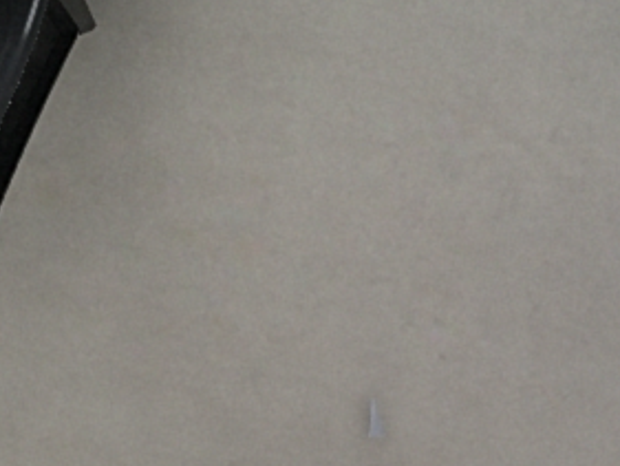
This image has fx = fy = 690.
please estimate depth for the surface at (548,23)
Roughly 9.3 inches.
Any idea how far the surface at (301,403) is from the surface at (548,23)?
6.4 inches
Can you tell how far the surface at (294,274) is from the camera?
Maybe 9.1 inches.
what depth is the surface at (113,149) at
Roughly 9.3 inches.
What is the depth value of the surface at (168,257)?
Close to 9.1 inches.
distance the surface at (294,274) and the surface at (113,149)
Around 3.0 inches, point to point.
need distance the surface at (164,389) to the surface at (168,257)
Roughly 1.8 inches.
